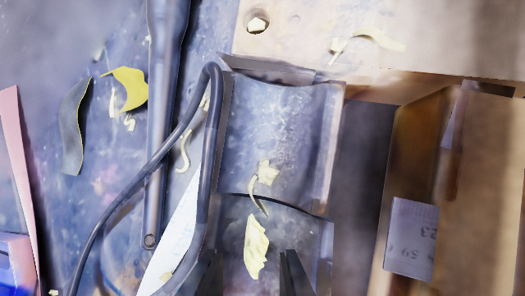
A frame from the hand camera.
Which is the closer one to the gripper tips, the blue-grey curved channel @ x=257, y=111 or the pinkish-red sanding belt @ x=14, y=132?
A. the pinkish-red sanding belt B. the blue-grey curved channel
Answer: B. the blue-grey curved channel
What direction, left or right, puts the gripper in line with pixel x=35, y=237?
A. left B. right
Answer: A. left
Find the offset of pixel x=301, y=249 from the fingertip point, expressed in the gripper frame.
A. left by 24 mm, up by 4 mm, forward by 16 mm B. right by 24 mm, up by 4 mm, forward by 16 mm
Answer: B. right by 24 mm, up by 4 mm, forward by 16 mm
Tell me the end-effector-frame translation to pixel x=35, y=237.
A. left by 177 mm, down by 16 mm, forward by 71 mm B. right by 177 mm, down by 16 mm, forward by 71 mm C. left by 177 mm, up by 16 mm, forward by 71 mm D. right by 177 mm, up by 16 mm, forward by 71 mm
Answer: A. left by 177 mm, down by 16 mm, forward by 71 mm
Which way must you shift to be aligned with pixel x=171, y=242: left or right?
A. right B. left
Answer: B. left
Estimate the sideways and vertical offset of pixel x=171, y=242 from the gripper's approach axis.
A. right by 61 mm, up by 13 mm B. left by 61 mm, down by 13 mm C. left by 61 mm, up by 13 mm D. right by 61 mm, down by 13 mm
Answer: B. left by 61 mm, down by 13 mm
